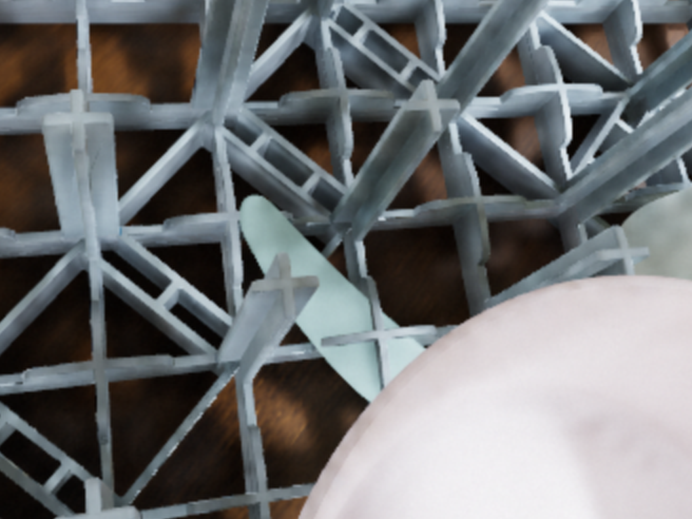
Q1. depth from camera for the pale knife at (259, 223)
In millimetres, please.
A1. About 238 mm

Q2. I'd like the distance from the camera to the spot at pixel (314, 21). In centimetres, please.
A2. About 27.4 cm

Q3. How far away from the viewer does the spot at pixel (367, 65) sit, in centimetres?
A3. About 27.5 cm

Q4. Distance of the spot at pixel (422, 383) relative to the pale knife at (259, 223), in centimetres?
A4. About 12.1 cm

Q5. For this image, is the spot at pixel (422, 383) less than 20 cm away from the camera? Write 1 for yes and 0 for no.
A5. 1

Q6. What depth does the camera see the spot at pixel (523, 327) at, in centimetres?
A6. About 13.2 cm

